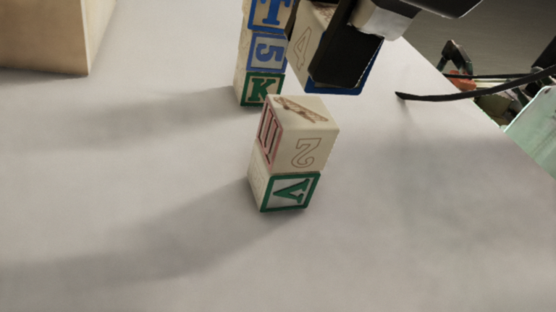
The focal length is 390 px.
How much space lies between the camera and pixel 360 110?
32.4 centimetres

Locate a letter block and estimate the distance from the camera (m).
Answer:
(295, 128), 0.181 m

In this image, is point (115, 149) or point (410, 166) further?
point (410, 166)

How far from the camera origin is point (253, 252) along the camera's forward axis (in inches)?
7.72

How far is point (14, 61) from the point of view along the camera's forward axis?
10.19 inches

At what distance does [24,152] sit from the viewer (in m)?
0.21

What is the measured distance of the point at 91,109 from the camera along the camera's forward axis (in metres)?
0.25

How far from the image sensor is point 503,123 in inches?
24.92

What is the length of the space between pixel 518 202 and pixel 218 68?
25.2cm

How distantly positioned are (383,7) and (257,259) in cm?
12.9

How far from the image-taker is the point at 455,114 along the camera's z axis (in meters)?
0.36

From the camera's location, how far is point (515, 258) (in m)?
0.24

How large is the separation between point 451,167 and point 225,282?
19.8 centimetres

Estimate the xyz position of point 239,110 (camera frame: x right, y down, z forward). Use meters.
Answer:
(-0.028, -0.034, 0.286)

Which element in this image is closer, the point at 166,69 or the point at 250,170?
the point at 250,170

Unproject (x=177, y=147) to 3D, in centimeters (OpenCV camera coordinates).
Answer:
(-6.3, -0.5, 24.1)

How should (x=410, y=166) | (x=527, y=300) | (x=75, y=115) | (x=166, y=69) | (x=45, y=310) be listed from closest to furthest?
1. (x=45, y=310)
2. (x=527, y=300)
3. (x=75, y=115)
4. (x=410, y=166)
5. (x=166, y=69)

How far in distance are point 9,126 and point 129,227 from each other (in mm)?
102
